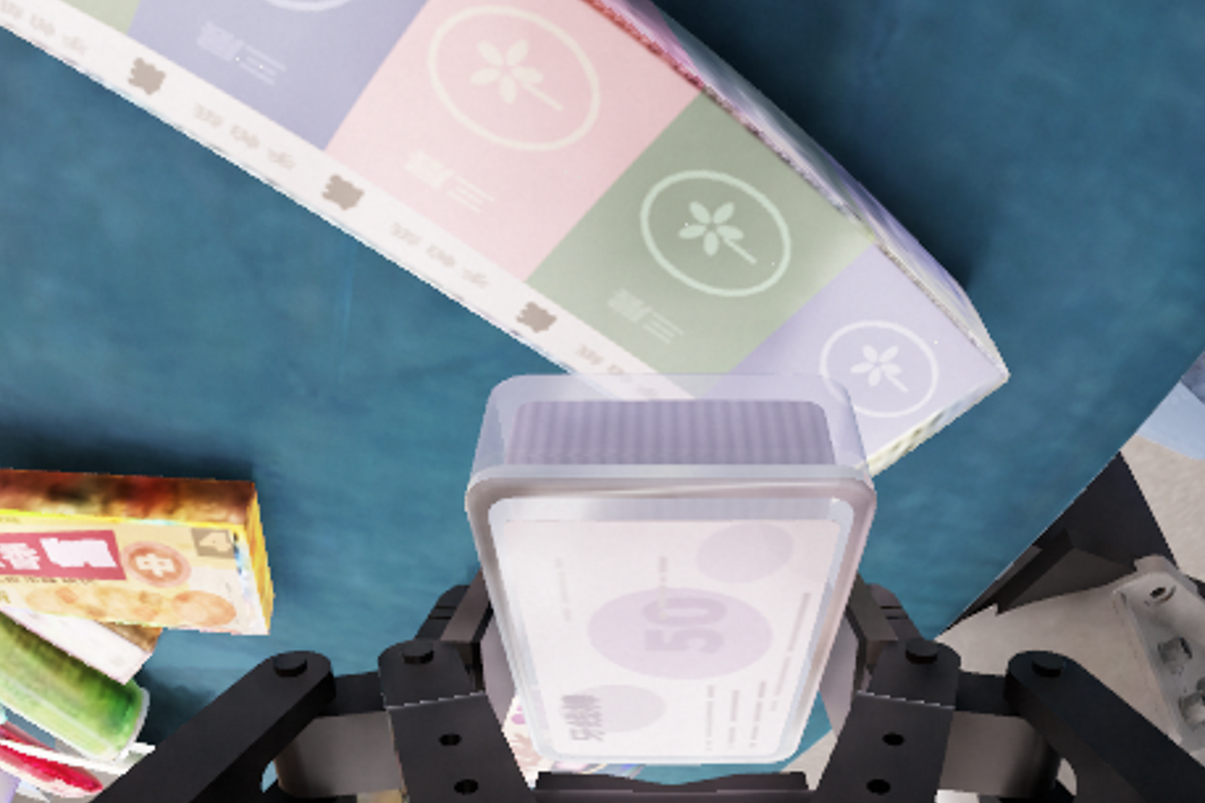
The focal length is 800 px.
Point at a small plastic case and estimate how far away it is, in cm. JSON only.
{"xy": [647, 612], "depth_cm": 12.5}
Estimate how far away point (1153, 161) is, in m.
0.183
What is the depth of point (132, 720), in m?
0.391
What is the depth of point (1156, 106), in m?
0.172
